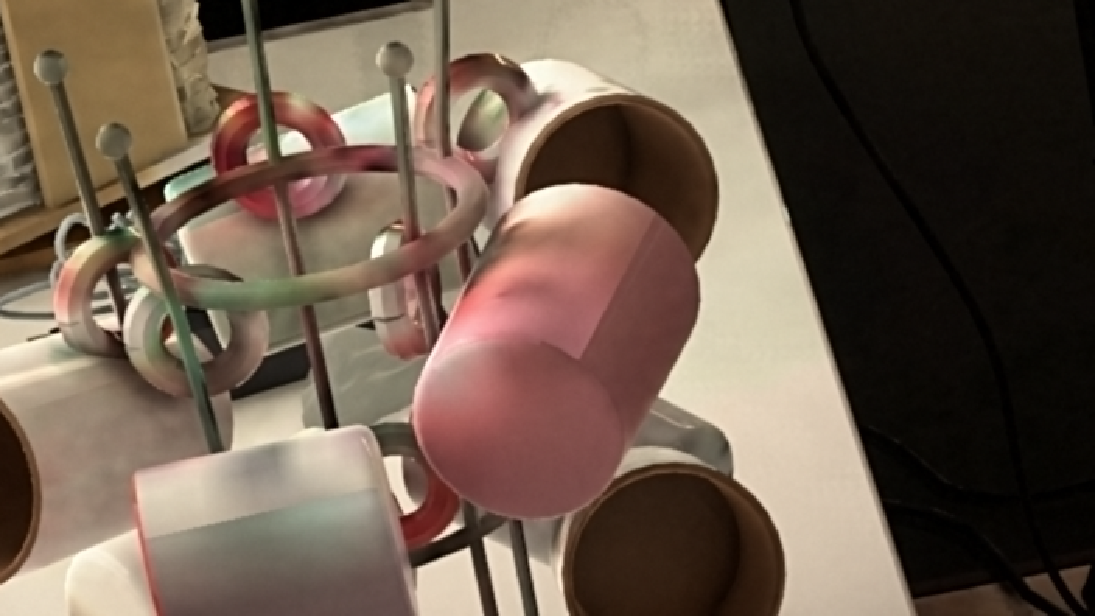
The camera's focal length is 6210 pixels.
Looking at the mug at [585, 273], how wide is it? -> Approx. 0.08 m.
What is the distance between the camera and the mug at [585, 273]? -> Approx. 2.36 m.
For the log: distance between the mug tree at [269, 171] and the mug at [585, 273]? -> Approx. 0.18 m.
